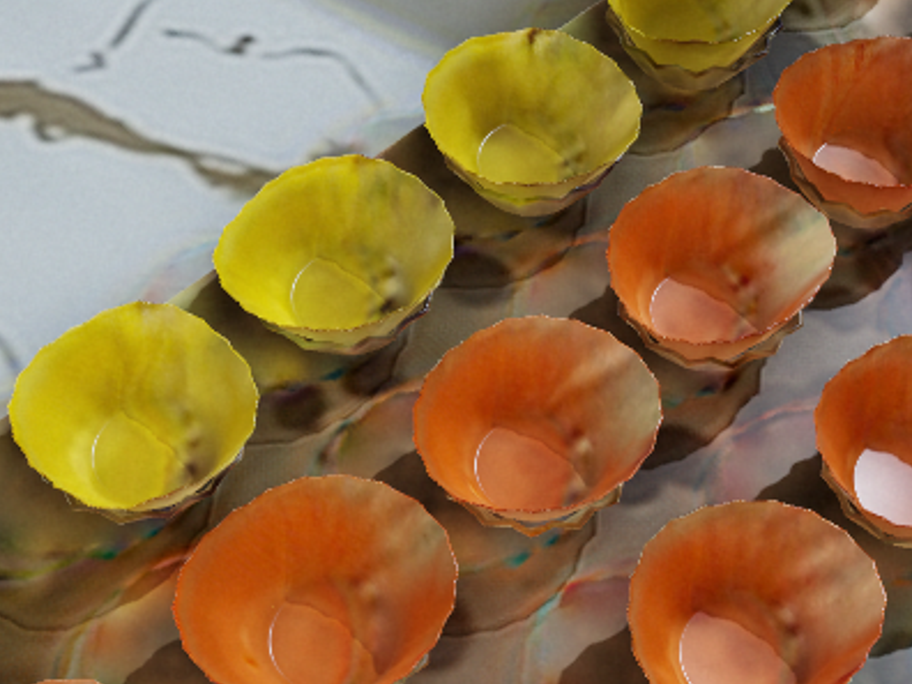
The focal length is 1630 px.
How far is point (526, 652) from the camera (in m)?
0.294
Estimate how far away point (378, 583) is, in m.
0.294
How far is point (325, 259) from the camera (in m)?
0.329
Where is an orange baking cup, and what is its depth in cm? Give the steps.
Position in the image: (275, 574)
Edges: (219, 683), (421, 502)
Size in the image = √((421 − 219)² + (683 − 502)²) = 271 px
Actual size ≈ 4.5 cm
Distance = focal length × actual size / size in the image = 1630 × 4.5 / 271 = 27.1 cm
